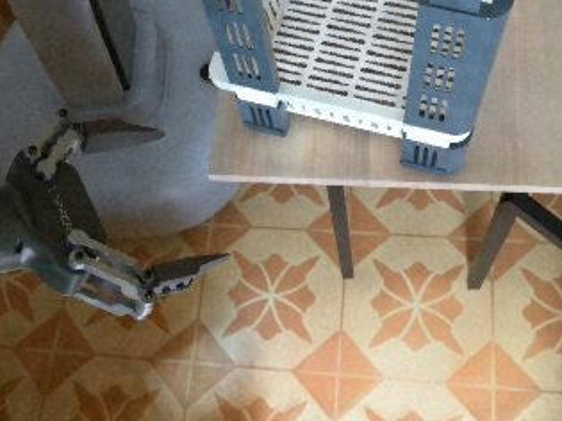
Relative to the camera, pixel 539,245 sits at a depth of 1.53 metres.
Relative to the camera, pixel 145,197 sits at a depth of 1.42 metres.
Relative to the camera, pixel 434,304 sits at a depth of 1.52 metres.
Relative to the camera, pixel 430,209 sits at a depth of 1.59 metres.
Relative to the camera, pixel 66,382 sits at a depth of 1.56 metres.
